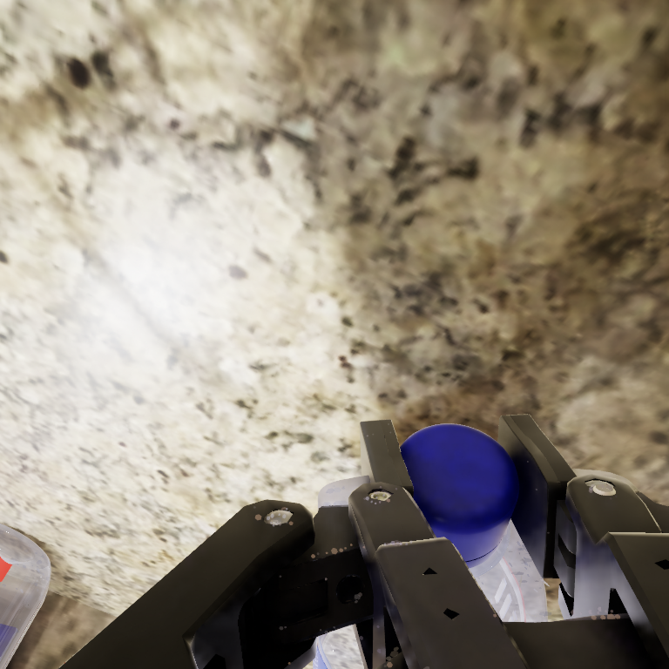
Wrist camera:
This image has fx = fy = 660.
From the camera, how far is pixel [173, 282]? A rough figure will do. The distance between the lens and pixel [173, 282] is 7 inches.
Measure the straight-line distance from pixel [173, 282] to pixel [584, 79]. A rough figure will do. The estimated distance from pixel [584, 79] to pixel [173, 282] is 5 inches.
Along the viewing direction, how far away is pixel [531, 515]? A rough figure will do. The z-distance from the camera to pixel [531, 515] is 6 inches.
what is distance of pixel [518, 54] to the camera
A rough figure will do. Relative to the camera, pixel [518, 54] sits at a depth of 5 inches.
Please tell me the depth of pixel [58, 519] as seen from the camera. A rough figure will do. The distance between the camera and pixel [58, 519] comes out to 12 inches.
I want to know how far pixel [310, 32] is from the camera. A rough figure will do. The z-distance from the camera to pixel [310, 32] is 5 inches.
